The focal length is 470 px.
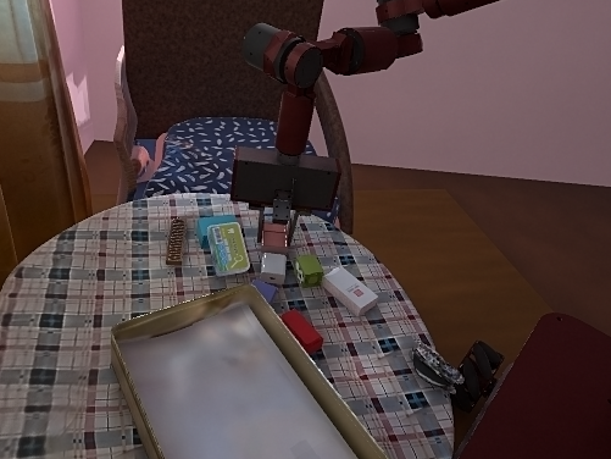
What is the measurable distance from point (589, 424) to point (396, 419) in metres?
0.528

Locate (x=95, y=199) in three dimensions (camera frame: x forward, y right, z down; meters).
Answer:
(1.694, -0.772, -0.111)

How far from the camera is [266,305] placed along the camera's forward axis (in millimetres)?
630

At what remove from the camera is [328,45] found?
684 mm

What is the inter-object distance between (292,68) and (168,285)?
1.167 ft

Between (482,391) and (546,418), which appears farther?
(482,391)

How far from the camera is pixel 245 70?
1.276 metres

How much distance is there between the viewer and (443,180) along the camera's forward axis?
2.263 m

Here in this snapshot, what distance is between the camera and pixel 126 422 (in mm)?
522

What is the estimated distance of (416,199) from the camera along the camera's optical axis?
2.081m

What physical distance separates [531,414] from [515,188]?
1.621 metres

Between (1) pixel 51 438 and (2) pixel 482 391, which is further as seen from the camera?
(2) pixel 482 391

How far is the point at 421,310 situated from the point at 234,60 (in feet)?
3.119

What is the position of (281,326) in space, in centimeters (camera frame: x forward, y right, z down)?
(60.9, -3.3, 12.3)

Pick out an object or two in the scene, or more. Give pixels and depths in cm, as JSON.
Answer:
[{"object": "brown slatted bar", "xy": [172, 249], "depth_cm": 74.4}, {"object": "white box", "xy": [343, 288], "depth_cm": 72.8}, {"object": "sequined hair clip", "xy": [439, 372], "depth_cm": 61.6}, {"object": "clear floss pick box", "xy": [227, 250], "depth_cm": 72.9}, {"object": "gold tin box", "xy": [335, 413], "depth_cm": 54.7}, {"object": "green toy brick", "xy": [310, 270], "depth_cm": 72.9}]

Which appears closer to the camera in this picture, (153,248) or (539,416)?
(153,248)

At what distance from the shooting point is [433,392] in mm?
634

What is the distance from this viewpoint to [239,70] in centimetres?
127.1
